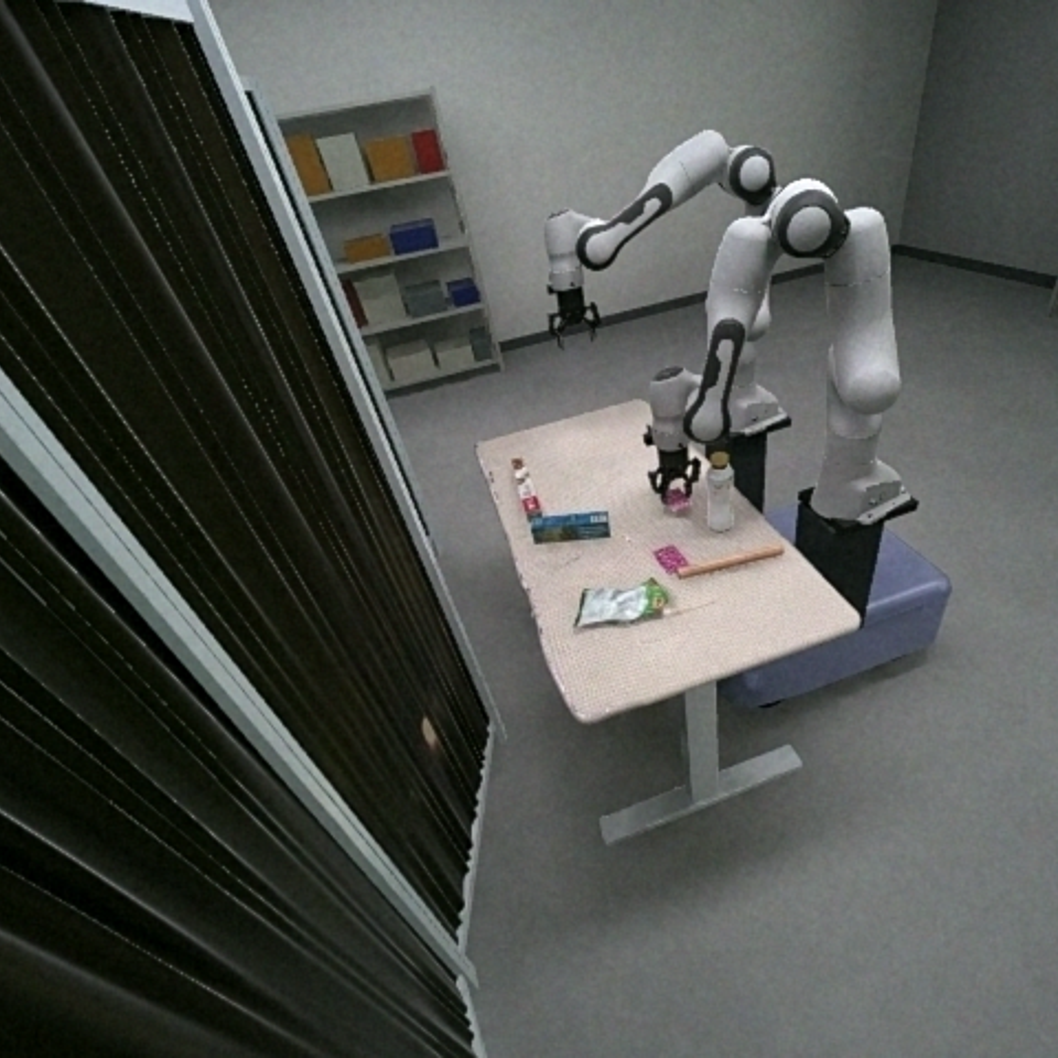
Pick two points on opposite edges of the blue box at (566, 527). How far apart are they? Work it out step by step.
Real span ≈ 19.7 cm
Edges: (531, 531), (610, 523)
Span in pixels = √((610 - 531)² + (531 - 523)²) = 79 px
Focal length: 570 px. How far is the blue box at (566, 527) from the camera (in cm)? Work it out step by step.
Depth = focal length × real span / span in pixels = 570 × 19.7 / 79 = 142.1 cm
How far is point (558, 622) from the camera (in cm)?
120.5
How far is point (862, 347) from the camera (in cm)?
106.2
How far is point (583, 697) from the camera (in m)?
1.044
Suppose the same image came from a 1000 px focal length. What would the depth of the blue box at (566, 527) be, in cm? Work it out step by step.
Depth = focal length × real span / span in pixels = 1000 × 19.7 / 79 = 249.4 cm
